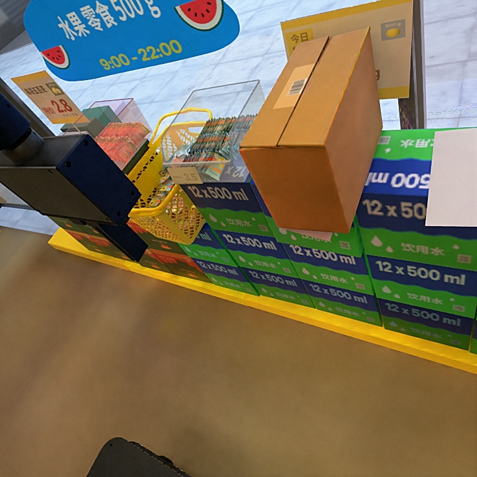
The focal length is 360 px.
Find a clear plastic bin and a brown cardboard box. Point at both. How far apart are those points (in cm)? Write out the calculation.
Clear plastic bin: at (238, 94), depth ≈ 110.9 cm
Brown cardboard box: at (308, 181), depth ≈ 69.3 cm
Gap across the image ≈ 36.0 cm
Depth gap = 110.9 - 69.3 = 41.6 cm
Distance = sqrt(gap across the image^2 + depth gap^2) = sqrt(36.0^2 + 41.6^2) = 55.0 cm
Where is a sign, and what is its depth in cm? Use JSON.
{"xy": [53, 105], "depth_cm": 154.3}
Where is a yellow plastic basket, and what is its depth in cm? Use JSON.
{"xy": [150, 179], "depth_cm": 145.5}
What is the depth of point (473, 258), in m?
0.860
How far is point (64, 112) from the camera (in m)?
1.550
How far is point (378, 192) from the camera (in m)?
0.820
